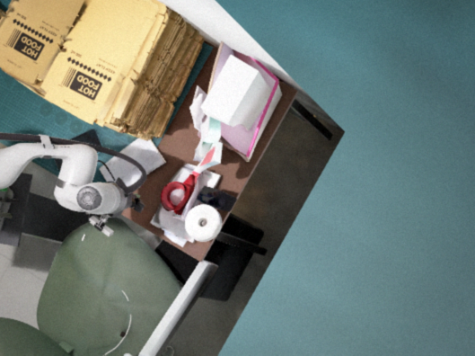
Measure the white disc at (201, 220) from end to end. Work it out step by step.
True size ≈ 11.6 cm
Endpoints: (190, 209), (216, 235)
Apparent size = √((216 − 190)² + (235 − 209)²) = 37 px
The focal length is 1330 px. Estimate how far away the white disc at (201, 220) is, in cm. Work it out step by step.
Depth = focal length × true size ÷ apparent size = 1330 × 11.6 ÷ 37 = 417.0 cm
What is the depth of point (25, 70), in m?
4.03
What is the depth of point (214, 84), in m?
3.81
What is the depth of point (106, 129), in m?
4.22
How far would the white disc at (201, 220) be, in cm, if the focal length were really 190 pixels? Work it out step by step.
Depth = focal length × true size ÷ apparent size = 190 × 11.6 ÷ 37 = 59.6 cm
